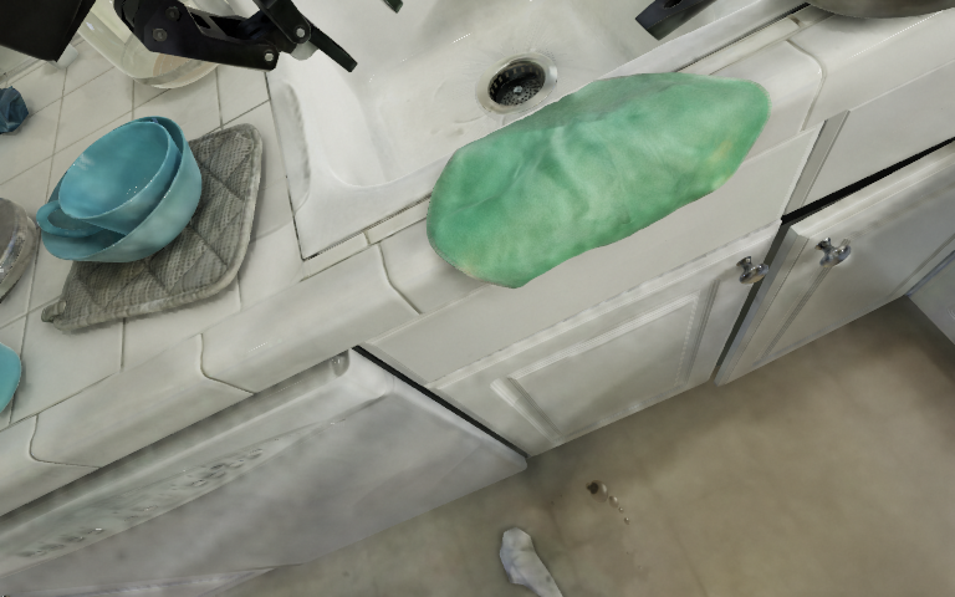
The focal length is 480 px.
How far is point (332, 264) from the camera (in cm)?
36.2
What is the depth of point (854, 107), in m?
0.367
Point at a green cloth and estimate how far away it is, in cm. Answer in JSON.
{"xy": [537, 167], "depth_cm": 31.1}
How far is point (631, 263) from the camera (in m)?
0.450
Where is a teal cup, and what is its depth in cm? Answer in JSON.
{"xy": [106, 195], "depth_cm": 42.6}
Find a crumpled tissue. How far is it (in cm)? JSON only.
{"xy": [520, 562], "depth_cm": 104.6}
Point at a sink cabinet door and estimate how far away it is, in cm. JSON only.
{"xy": [867, 259], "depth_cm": 64.1}
